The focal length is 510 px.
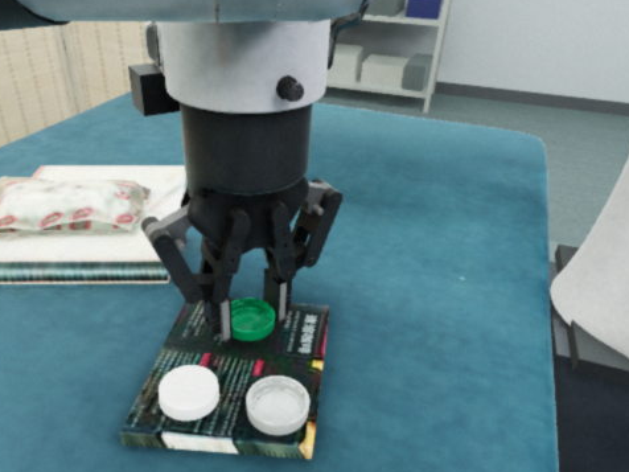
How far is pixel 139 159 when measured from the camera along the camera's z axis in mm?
670

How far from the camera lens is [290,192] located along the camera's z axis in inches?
12.88

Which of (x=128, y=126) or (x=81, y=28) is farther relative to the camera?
(x=81, y=28)

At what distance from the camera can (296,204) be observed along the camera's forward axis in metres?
0.335

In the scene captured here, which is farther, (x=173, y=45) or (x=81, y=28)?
(x=81, y=28)

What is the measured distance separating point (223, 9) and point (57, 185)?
0.371 m

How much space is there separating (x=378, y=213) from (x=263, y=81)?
0.354 metres

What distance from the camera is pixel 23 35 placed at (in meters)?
0.964

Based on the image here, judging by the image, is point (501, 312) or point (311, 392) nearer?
point (311, 392)

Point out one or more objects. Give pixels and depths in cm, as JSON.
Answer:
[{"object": "green cap", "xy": [254, 315], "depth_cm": 38.6}]

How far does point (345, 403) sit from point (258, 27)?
0.242 m

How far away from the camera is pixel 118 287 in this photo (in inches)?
17.15

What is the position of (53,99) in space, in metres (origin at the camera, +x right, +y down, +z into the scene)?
(-0.566, -0.295, 1.085)

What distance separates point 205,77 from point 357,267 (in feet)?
0.922

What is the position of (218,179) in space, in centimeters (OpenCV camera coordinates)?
(-5.2, -3.1, 27.8)

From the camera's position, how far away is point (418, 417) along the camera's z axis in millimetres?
342

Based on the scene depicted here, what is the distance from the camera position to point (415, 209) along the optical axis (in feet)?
1.957

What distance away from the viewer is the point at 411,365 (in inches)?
15.08
